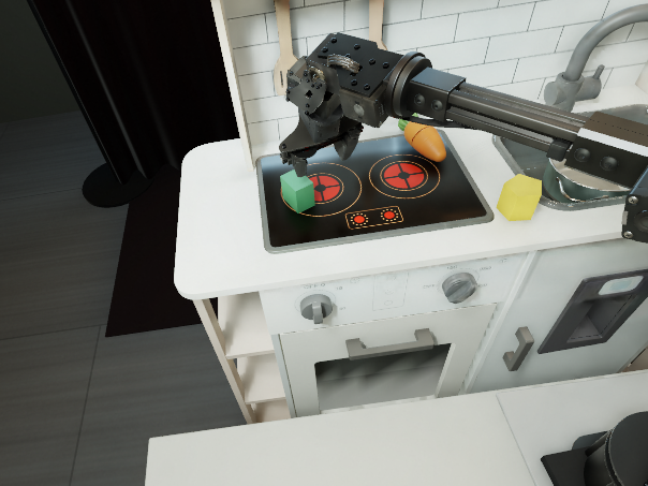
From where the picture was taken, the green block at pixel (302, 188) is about 22.0 inches away.
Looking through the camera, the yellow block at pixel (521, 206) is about 21.5 inches away.
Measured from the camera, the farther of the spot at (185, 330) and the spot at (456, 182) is the spot at (185, 330).
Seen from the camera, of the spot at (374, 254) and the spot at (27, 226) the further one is the spot at (27, 226).
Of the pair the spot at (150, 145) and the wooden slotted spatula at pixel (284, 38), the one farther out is the spot at (150, 145).
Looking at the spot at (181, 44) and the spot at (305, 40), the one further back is the spot at (181, 44).
